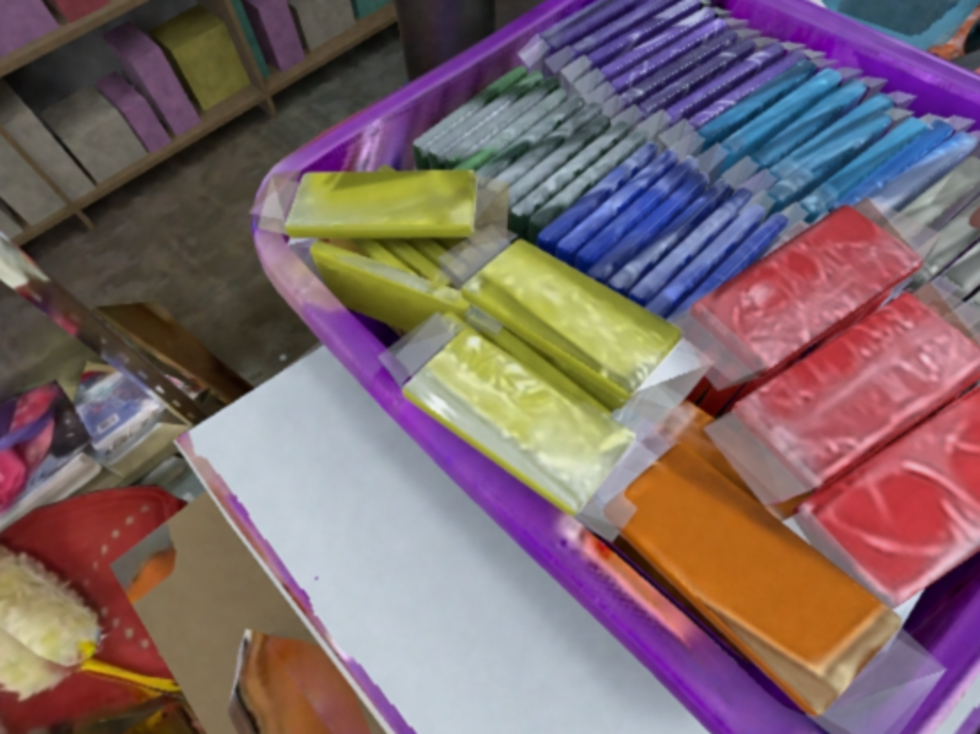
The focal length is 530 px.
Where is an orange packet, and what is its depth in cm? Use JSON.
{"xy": [690, 517], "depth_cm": 14.4}
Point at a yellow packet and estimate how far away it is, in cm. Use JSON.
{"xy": [457, 197], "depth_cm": 19.2}
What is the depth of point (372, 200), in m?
0.194
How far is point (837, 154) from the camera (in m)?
0.201
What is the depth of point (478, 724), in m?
0.193
